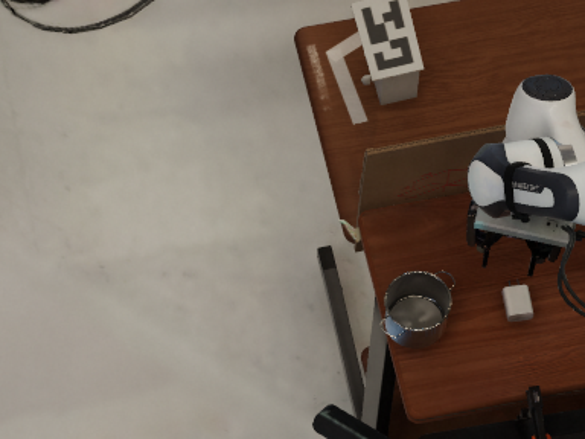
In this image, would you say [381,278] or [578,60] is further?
[578,60]

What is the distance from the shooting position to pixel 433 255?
4280mm

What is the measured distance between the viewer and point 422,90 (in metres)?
4.563

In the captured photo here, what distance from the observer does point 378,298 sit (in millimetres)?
4248

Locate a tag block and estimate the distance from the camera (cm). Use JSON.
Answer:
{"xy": [404, 60], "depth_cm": 445.2}

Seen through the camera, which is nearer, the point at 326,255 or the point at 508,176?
the point at 508,176

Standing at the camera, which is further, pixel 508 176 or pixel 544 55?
pixel 544 55

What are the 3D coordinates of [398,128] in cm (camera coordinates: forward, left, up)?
(452.8, -16.6, 14.2)

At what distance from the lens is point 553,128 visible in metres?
3.862

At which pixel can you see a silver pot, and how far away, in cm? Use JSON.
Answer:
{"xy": [421, 301], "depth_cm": 423.9}

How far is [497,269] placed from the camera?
4271mm

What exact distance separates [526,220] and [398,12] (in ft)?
2.548

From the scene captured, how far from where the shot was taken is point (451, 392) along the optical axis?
417.1 centimetres

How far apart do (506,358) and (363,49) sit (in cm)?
65.0

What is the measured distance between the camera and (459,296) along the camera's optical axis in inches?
167.23

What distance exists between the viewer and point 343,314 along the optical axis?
5027mm

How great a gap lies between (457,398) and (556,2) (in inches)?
31.44

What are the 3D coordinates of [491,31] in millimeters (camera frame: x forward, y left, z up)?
(4620, -318, 301)

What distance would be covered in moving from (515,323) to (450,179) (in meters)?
0.243

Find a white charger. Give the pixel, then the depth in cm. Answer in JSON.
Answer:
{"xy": [518, 298], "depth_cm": 422.1}
